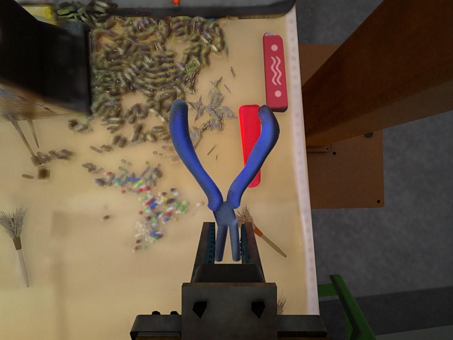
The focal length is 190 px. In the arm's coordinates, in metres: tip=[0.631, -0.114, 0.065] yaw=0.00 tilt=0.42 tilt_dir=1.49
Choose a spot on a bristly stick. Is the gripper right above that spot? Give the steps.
Bristly stick: pixel (241, 220)
Spot straight below the gripper: (225, 220)
Offset right in the picture ≈ 0.015 m
Offset up in the picture ≈ 0.003 m
Picture right, in the arm's axes = (cos(yaw), sin(yaw)) = (cos(0.00), sin(0.00)) = (1.000, 0.000)
Picture up, in the arm's axes = (-sin(yaw), cos(yaw)) = (0.000, 1.000)
Move = offset right × picture right + offset up × picture up = 0.015 × (1.000, 0.000) + 0.003 × (0.000, 1.000) = (0.015, 0.003) m
New position = tip + move = (0.631, -0.114) + (0.015, 0.003) = (0.646, -0.111) m
Length of the move = √(0.015² + 0.003²) = 0.015 m
Lined up (within 0.02 m)? 0.015 < 0.02, so yes
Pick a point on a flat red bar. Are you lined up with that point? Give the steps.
Flat red bar: pixel (275, 85)
Spot straight below the gripper: (225, 220)
Offset right in the picture ≈ 0.049 m
Offset up in the picture ≈ 0.137 m
Picture right, in the arm's axes = (cos(yaw), sin(yaw)) = (cos(0.00), sin(0.00)) = (1.000, 0.000)
Picture up, in the arm's axes = (-sin(yaw), cos(yaw)) = (0.000, 1.000)
Move = offset right × picture right + offset up × picture up = 0.049 × (1.000, 0.000) + 0.137 × (0.000, 1.000) = (0.049, 0.137) m
New position = tip + move = (0.631, -0.114) + (0.049, 0.137) = (0.680, 0.023) m
Length of the move = √(0.049² + 0.137²) = 0.145 m
Lined up (within 0.02 m)? 0.145 ≥ 0.02, so no
